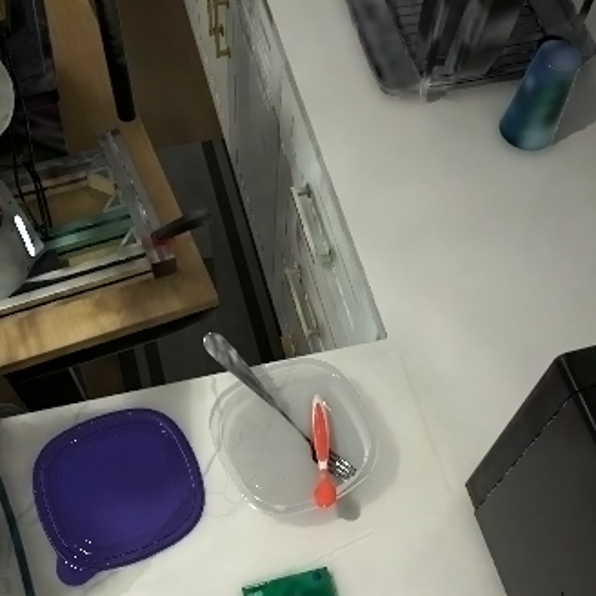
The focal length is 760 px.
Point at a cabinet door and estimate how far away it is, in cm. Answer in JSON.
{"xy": [246, 95], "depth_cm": 164.4}
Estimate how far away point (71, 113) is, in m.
1.291
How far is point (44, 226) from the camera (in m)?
1.121
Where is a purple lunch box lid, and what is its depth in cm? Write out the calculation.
Pixel: (111, 489)
Edge pixels: (40, 520), (195, 457)
Apparent size = √((195 - 40)² + (520 - 457)²) = 167 px
Physical size ≈ 17.4 cm
Depth = focal length × physical size / apparent size = 760 × 17.4 / 167 = 79.2 cm
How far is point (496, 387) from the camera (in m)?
0.941
